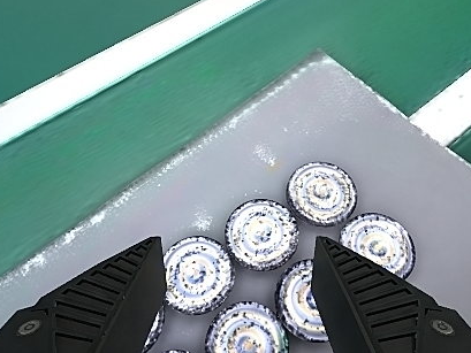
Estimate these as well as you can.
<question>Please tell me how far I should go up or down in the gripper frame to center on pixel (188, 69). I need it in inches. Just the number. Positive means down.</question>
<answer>-3.3</answer>
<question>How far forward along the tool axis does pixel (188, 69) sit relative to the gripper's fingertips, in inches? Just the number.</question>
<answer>6.9</answer>
